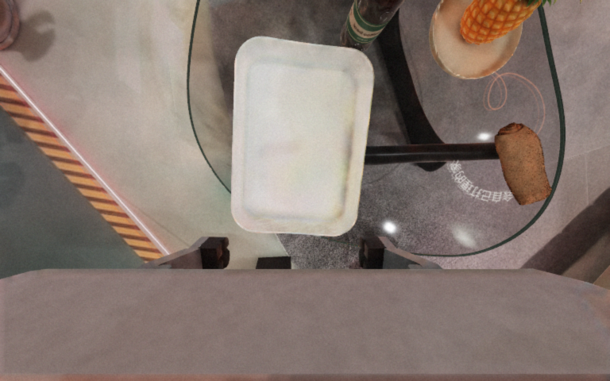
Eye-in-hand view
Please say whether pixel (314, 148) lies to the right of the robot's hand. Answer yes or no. yes
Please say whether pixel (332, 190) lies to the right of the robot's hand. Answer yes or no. yes
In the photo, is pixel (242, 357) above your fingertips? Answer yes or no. no
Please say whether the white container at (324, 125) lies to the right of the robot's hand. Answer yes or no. yes
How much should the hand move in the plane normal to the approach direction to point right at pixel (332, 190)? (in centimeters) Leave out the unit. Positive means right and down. 7.0, 5.1
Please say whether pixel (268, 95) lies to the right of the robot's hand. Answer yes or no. no
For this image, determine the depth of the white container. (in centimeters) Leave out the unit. 47.7
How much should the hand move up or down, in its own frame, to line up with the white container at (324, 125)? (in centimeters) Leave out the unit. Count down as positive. -9.6
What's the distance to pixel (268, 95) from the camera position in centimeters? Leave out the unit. 45.7
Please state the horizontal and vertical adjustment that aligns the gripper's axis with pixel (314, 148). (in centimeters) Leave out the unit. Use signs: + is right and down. 2.7, -4.5
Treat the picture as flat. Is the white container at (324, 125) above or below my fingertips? above
